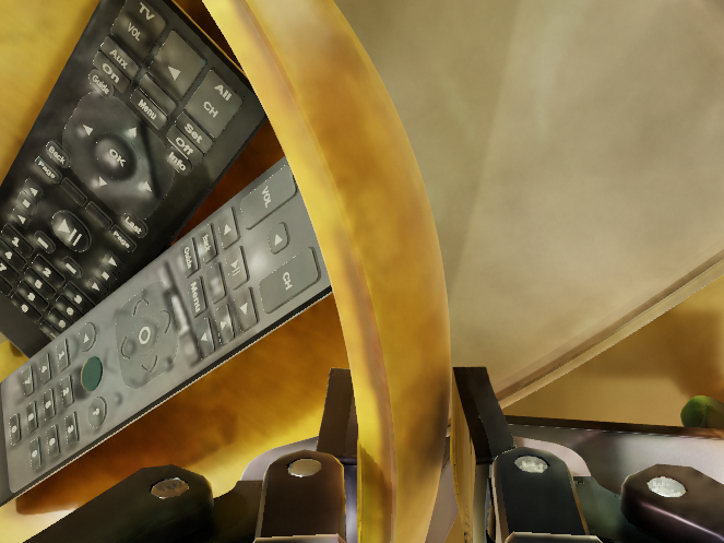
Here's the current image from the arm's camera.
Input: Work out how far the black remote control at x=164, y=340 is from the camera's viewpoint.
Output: 24 centimetres
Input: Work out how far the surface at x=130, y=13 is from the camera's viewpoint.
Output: 21 centimetres
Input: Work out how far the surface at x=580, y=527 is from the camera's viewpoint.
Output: 10 centimetres
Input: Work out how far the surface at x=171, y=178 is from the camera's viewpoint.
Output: 24 centimetres
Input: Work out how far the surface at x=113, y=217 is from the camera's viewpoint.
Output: 25 centimetres
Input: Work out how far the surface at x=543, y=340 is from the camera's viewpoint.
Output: 37 centimetres
